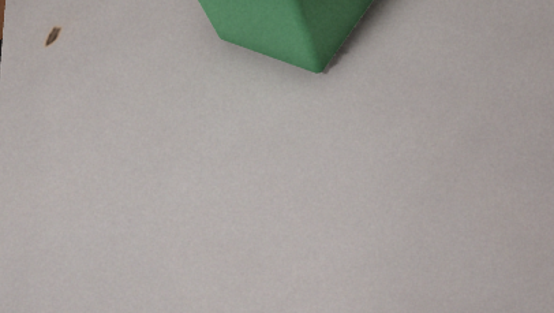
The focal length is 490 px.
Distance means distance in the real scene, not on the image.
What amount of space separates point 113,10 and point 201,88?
0.073 meters

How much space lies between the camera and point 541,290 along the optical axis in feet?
0.381

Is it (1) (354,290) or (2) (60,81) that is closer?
(1) (354,290)

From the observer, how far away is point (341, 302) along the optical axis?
12.7 cm

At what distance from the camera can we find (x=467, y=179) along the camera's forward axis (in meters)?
0.133

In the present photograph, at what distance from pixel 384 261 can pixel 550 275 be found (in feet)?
0.121

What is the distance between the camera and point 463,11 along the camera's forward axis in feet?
0.526

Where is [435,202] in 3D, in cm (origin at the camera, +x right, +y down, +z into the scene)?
(4.2, 1.2, 13.3)

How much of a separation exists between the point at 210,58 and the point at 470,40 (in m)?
0.089

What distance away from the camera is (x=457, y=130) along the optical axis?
14.1cm

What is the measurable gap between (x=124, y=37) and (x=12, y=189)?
0.250 feet

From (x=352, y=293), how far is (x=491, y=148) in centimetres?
5.4

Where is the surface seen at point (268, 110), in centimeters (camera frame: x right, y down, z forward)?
(-0.3, -1.5, 16.5)

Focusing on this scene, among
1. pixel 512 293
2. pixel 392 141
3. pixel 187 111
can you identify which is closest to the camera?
pixel 512 293

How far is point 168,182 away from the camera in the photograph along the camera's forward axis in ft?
0.533

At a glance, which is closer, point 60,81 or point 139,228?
point 139,228

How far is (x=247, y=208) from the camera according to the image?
0.488 feet

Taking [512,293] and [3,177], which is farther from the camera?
[3,177]

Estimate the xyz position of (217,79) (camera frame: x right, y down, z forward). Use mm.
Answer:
(-22, -28, 178)

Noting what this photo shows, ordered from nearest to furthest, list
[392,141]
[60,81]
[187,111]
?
1. [392,141]
2. [187,111]
3. [60,81]

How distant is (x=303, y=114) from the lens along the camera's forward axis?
16.0 cm

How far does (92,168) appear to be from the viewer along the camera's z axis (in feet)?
0.577

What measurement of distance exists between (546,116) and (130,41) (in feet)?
0.506
